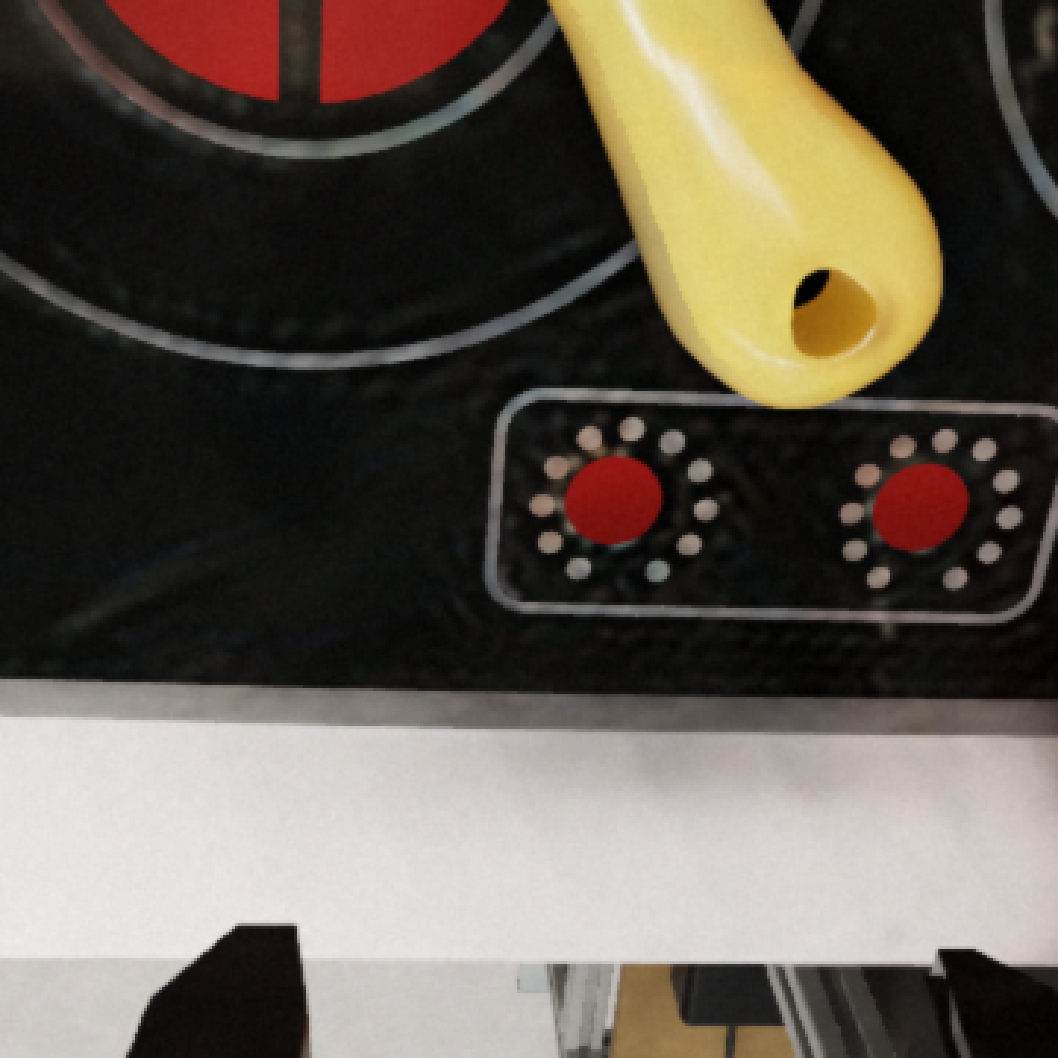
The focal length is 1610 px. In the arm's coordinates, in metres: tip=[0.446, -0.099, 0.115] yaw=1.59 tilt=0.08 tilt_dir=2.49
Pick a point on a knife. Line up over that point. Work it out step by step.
Knife: at (727, 160)
Going straight down, the gripper lands at: (538, 654)
Gap right in the image ~ 0.015 m
Gap up in the image ~ 0.065 m
Image right, in the arm's axes = (cos(yaw), sin(yaw)) = (cos(1.59), sin(1.59)) = (-0.019, 1.000)
Image up, in the arm's axes = (-sin(yaw), cos(yaw)) = (-1.000, -0.019)
Move = gap right * image right + gap up * image up = 0.015 * (-0.019, 1.000) + 0.065 * (-1.000, -0.019) = (-0.065, 0.014) m
Target = tip + move = (0.446, -0.099) + (-0.065, 0.014) = (0.381, -0.085) m
Length of the move = sqrt((-0.065)**2 + 0.014**2) = 0.066 m
Lined up before moving (within 0.02 m)? 0.066 >= 0.02, so no
